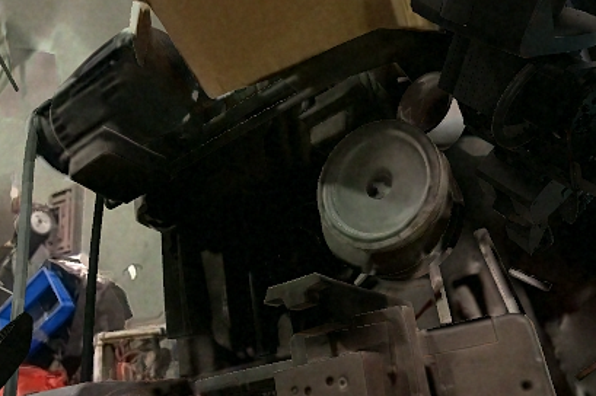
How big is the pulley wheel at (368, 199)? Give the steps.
Actual size ≈ 15.9 cm
Edge pixels: (333, 235), (429, 139)
Size in the image = sqrt((429 - 333)^2 + (235 - 139)^2) = 136 px
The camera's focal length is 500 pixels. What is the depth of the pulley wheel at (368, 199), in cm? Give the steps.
Distance = focal length * actual size / size in the image = 500 * 15.9 / 136 = 58.5 cm
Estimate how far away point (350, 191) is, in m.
0.643
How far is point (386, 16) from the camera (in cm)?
42.4
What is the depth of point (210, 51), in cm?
50.8
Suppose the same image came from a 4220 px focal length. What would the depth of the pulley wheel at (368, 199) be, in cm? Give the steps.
Distance = focal length * actual size / size in the image = 4220 * 15.9 / 136 = 493.4 cm
